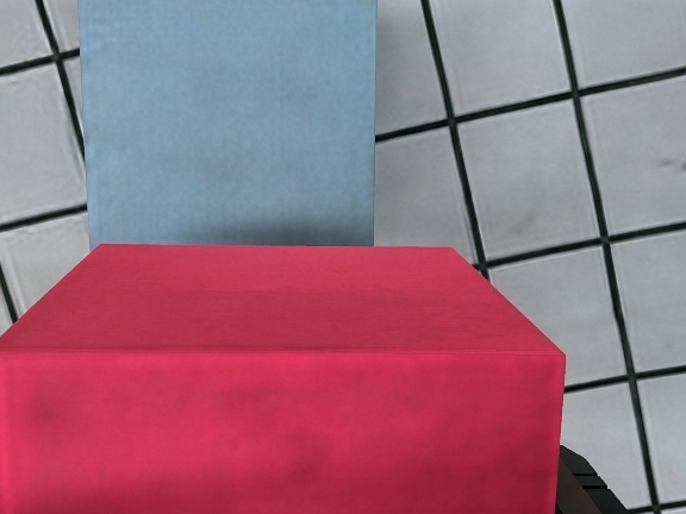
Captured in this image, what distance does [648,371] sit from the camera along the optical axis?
0.296m

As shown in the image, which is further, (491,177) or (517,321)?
(491,177)

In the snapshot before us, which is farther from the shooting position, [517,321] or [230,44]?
[230,44]

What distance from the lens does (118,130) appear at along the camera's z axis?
0.210 m

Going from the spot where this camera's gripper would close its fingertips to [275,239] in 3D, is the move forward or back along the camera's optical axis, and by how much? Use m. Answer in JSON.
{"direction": "forward", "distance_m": 0.068}

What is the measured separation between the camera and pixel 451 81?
279mm

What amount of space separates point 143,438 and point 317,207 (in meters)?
0.116

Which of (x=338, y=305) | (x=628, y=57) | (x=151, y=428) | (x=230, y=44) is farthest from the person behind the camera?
(x=628, y=57)

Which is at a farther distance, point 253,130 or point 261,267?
point 253,130

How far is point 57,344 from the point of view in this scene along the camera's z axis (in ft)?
0.346

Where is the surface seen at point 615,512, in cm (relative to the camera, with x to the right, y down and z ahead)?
(3.7, 3.5, 12.2)

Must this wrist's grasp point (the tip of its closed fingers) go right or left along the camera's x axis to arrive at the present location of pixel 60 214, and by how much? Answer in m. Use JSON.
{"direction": "left", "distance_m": 0.081}

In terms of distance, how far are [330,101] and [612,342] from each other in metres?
0.140

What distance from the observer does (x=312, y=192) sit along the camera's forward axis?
214 mm

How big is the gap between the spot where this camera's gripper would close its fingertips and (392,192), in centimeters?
15.1

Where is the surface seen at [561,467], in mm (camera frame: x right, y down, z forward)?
(31, 30, 127)

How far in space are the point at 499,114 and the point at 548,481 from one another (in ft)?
0.613

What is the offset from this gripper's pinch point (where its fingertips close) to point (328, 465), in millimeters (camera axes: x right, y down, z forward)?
(9, -10, -40)

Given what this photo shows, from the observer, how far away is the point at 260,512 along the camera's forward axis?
10.9cm

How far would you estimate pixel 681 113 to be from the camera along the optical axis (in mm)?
280

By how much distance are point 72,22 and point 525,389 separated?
8.45 inches

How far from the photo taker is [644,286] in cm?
29.0

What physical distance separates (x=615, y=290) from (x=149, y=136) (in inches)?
6.36

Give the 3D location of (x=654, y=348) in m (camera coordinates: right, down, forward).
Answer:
(0.101, 0.030, 0.294)

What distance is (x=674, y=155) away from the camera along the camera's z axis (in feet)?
0.924

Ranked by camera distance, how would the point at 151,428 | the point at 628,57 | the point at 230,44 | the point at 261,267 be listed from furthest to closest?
1. the point at 628,57
2. the point at 230,44
3. the point at 261,267
4. the point at 151,428

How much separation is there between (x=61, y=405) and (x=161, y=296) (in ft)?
0.096
